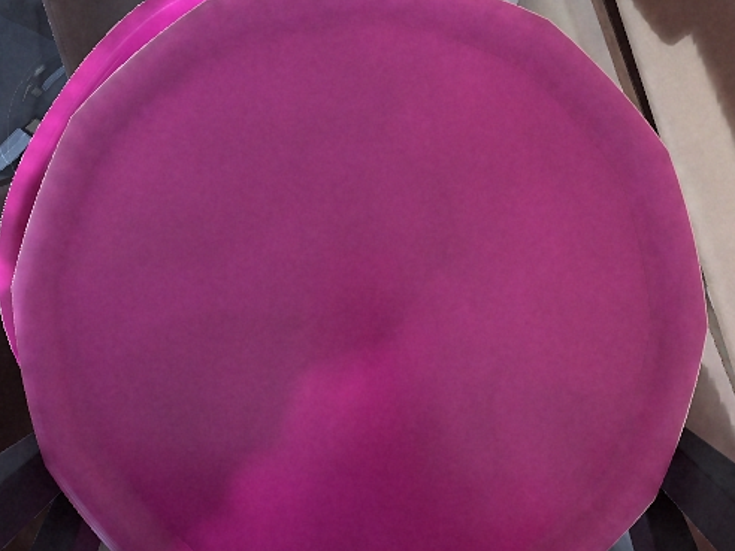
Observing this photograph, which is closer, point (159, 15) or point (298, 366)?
point (298, 366)

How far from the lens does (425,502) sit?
3.38 inches

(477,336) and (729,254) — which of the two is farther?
(729,254)

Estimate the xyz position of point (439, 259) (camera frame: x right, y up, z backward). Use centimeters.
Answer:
(1.1, 0.3, -8.6)

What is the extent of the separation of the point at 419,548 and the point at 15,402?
40.2cm

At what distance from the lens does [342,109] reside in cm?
8.7

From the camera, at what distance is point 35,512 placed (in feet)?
0.30

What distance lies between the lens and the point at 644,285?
3.36 inches

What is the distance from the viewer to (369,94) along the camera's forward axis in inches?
3.43

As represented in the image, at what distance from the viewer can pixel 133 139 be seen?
0.09 m

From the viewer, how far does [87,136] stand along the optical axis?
3.42 inches

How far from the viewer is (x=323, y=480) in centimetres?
8.6

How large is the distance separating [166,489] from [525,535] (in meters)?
0.05

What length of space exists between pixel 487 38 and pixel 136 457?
83 mm

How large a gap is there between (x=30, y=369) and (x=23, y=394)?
38.0 cm

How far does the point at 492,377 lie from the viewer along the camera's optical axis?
0.09 metres

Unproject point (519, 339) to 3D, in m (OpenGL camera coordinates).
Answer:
(0.023, -0.010, -0.086)

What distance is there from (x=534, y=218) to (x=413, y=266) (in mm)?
20

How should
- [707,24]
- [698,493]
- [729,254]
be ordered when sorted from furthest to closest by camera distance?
[729,254]
[707,24]
[698,493]

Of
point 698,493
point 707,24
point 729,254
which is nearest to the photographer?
point 698,493

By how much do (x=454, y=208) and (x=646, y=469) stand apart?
4.8 centimetres

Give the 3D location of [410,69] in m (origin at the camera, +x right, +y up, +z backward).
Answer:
(0.007, 0.032, -0.087)

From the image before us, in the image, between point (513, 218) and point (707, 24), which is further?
point (707, 24)
